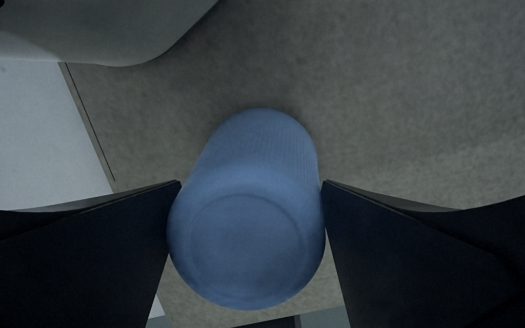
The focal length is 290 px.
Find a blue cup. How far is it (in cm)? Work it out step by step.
Position in the image: (271, 246)
Edges: (189, 174), (324, 250)
Size in the image = sqrt((324 - 189)^2 + (250 - 174)^2) = 155 px
True size ≈ 5.3 cm
Distance from the camera = focal length * true size / size in the image = 290 * 5.3 / 155 = 9.9 cm
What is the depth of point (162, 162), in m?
0.20
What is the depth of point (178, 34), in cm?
16.2
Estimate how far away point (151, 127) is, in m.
0.20
